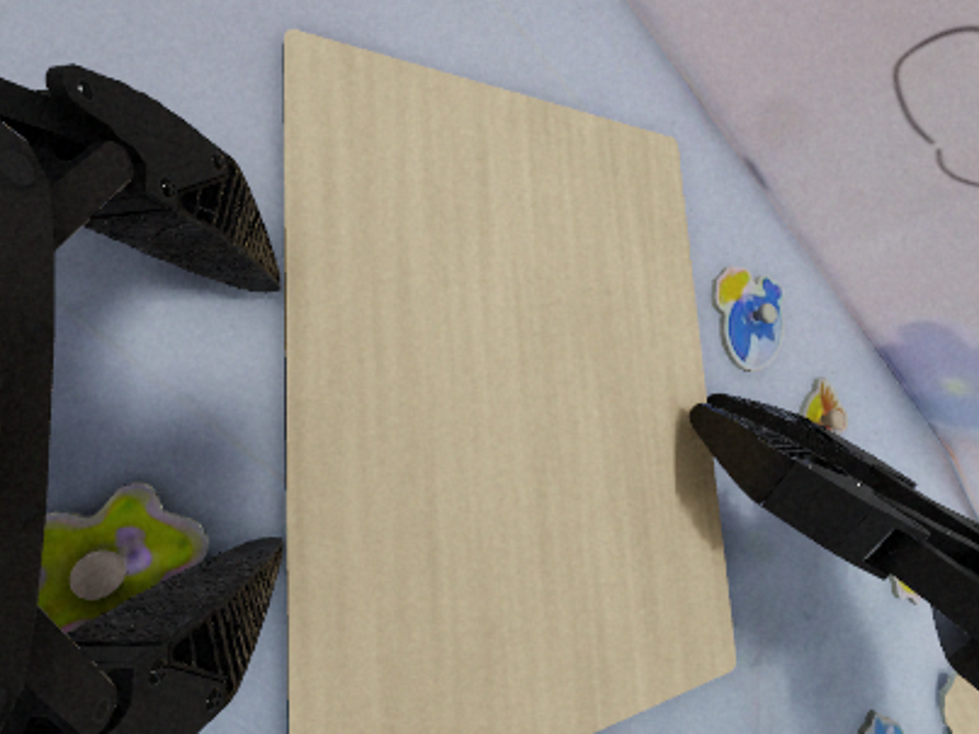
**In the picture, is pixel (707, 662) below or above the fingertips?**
Below

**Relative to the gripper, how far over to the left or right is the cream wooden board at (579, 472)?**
Right: 119 millimetres

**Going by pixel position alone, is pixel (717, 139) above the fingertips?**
Yes

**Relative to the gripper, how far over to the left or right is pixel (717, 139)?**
Right: 225 millimetres

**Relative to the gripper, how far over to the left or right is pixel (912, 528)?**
Right: 243 millimetres

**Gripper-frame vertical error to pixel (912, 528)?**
Down: 46 millimetres

